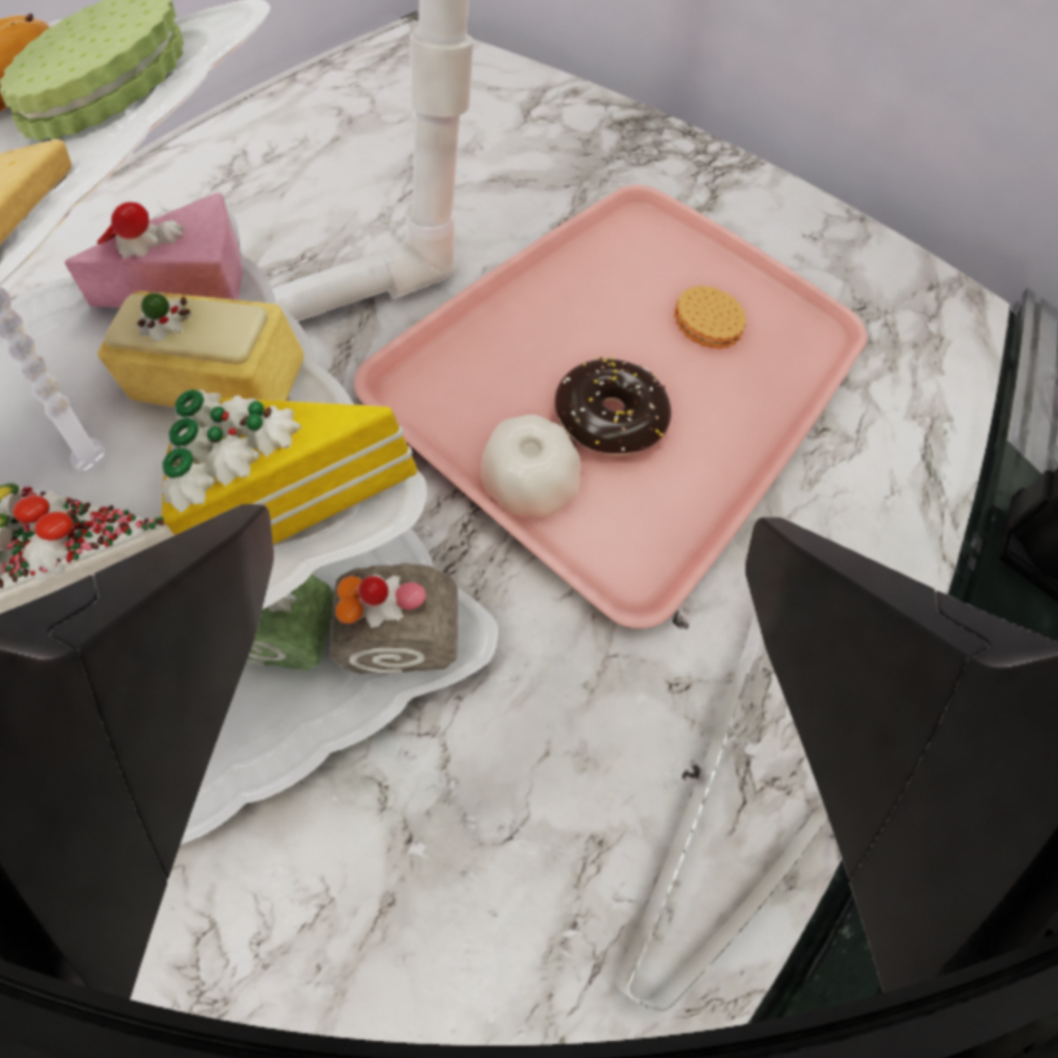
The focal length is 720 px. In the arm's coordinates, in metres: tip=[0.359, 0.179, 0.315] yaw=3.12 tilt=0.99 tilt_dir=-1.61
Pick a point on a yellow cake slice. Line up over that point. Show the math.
Yellow cake slice: pixel (229, 443)
Going straight down, the gripper lands at: (460, 772)
Error right in the picture ~ -0.072 m
Error up in the picture ~ 0.056 m
Picture right, in the arm's axes = (cos(yaw), sin(yaw)) = (cos(3.12), sin(3.12)) = (-1.000, 0.022)
Picture up, in the arm's axes = (-sin(yaw), cos(yaw)) = (-0.022, -1.000)
Move = error right * picture right + error up * picture up = -0.072 * (-1.000, 0.022) + 0.056 * (-0.022, -1.000) = (0.071, -0.058) m
New position = tip + move = (0.359, 0.179) + (0.071, -0.058) = (0.430, 0.121) m
Distance to move = sqrt(0.071**2 + (-0.058)**2) = 0.092 m
Lined up already (within 0.02 m)? 0.092 >= 0.02, so no
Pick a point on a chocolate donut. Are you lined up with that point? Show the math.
Chocolate donut: pixel (639, 390)
Going straight down, the gripper lands at: (460, 772)
Error right in the picture ~ 0.096 m
Error up in the picture ~ 0.209 m
Picture right, in the arm's axes = (cos(yaw), sin(yaw)) = (cos(3.12), sin(3.12)) = (-1.000, 0.022)
Picture up, in the arm's axes = (-sin(yaw), cos(yaw)) = (-0.022, -1.000)
Move = error right * picture right + error up * picture up = 0.096 * (-1.000, 0.022) + 0.209 * (-0.022, -1.000) = (-0.101, -0.207) m
New position = tip + move = (0.359, 0.179) + (-0.101, -0.207) = (0.258, -0.028) m
Distance to move = sqrt((-0.101)**2 + (-0.207)**2) = 0.230 m
Lined up (within 0.02 m)? 0.230 >= 0.02, so no
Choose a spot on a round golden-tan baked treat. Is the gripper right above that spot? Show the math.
Round golden-tan baked treat: pixel (707, 303)
Going straight down, the gripper lands at: (460, 772)
Error right in the picture ~ 0.158 m
Error up in the picture ~ 0.296 m
Picture right, in the arm's axes = (cos(yaw), sin(yaw)) = (cos(3.12), sin(3.12)) = (-1.000, 0.022)
Picture up, in the arm's axes = (-sin(yaw), cos(yaw)) = (-0.022, -1.000)
Move = error right * picture right + error up * picture up = 0.158 * (-1.000, 0.022) + 0.296 * (-0.022, -1.000) = (-0.165, -0.293) m
New position = tip + move = (0.359, 0.179) + (-0.165, -0.293) = (0.194, -0.114) m
Distance to move = sqrt((-0.165)**2 + (-0.293)**2) = 0.336 m
Lined up (within 0.02 m)? 0.336 >= 0.02, so no
